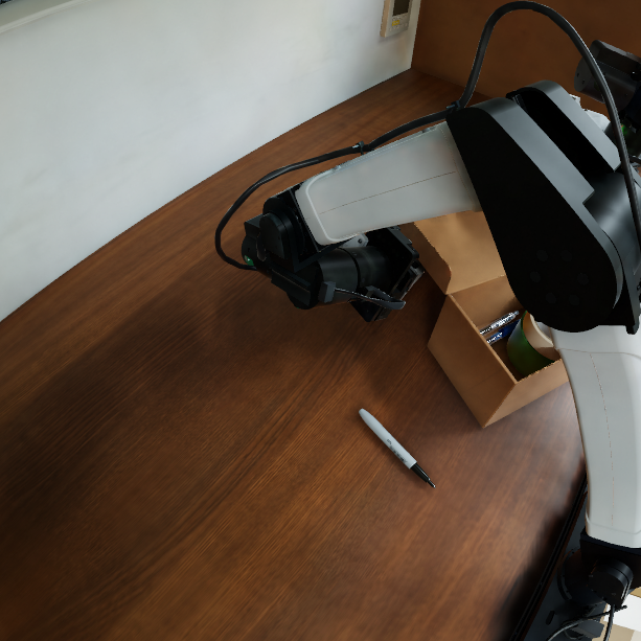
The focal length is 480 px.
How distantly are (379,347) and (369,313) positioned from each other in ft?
0.264

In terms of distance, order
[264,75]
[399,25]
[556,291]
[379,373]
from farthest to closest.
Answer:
[399,25] → [264,75] → [379,373] → [556,291]

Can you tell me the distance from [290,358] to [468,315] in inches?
9.15

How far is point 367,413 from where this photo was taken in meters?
0.530

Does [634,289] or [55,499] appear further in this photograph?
[55,499]

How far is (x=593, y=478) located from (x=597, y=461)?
1.9cm

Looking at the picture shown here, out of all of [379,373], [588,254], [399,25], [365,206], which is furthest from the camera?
[399,25]

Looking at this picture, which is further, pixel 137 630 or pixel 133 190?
pixel 133 190

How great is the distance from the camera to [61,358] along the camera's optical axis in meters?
0.555

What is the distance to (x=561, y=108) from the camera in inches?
8.75

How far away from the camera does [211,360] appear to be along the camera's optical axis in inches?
22.60

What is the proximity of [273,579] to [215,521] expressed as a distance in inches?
3.28

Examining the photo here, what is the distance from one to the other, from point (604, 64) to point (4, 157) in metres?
0.708

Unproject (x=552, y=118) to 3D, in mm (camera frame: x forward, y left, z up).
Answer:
(242, -137, 118)

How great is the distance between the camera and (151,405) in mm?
528

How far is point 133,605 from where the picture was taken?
1.265 feet

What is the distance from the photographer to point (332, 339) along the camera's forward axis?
607 millimetres

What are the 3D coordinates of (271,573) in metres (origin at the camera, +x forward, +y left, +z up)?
(0.422, 0.048, -0.247)

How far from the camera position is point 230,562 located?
42.6 cm

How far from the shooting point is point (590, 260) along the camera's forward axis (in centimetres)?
19.3

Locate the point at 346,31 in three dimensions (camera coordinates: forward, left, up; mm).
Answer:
(890, -53, 612)

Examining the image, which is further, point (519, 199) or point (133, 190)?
point (133, 190)

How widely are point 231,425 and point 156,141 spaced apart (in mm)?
438
